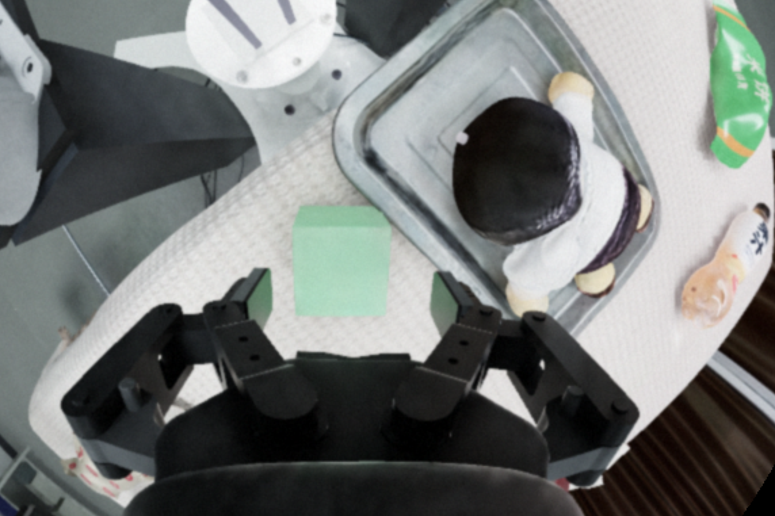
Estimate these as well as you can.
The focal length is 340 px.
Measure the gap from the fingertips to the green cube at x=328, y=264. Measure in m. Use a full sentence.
Right now, the green cube at x=328, y=264 is 0.022 meters from the gripper tips.

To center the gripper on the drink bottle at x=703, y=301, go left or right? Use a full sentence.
To bring the tool in line with the drink bottle at x=703, y=301, nudge it right.

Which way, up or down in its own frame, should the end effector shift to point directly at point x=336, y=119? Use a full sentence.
To aim directly at point x=336, y=119, the end effector must shift, in its own frame, up.

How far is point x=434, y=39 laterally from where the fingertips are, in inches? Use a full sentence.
Relative to the jaws, the side-to-side position of point x=434, y=39 is 1.9 inches to the right.

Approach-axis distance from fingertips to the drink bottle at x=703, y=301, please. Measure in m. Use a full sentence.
The gripper's remaining advance to be level with the drink bottle at x=703, y=301 is 0.039 meters.

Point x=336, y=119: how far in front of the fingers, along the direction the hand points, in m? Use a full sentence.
Depth-wise, along the approach, point x=336, y=119 lies in front of the fingers by 0.048 meters.

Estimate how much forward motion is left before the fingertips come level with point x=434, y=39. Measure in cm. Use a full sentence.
Along the gripper's pointing direction, point x=434, y=39 lies ahead of the fingertips by 4.9 centimeters.

